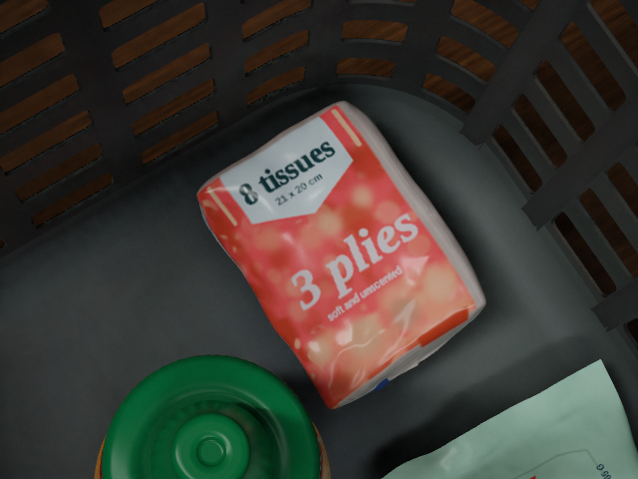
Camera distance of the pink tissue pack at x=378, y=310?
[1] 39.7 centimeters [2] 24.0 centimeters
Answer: [1]
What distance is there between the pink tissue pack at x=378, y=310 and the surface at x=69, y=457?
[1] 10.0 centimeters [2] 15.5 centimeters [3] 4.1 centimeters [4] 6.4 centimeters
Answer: [1]
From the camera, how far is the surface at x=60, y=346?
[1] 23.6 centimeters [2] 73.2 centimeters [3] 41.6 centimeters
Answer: [3]
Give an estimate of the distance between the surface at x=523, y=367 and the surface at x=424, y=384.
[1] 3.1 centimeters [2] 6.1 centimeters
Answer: [1]
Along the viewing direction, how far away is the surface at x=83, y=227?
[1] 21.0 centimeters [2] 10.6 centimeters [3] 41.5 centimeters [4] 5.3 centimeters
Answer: [3]
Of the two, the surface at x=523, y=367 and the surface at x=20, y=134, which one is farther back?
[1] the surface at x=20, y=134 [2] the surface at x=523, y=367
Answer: [2]
